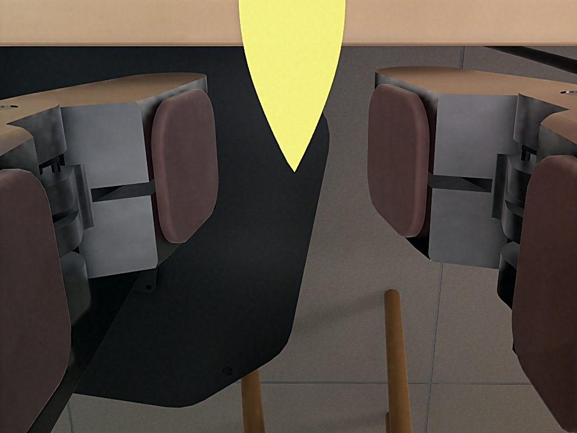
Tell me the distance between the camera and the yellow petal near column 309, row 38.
About 14.5 cm

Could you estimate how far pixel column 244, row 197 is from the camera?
About 66.7 cm

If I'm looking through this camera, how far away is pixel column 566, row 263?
About 6.4 cm

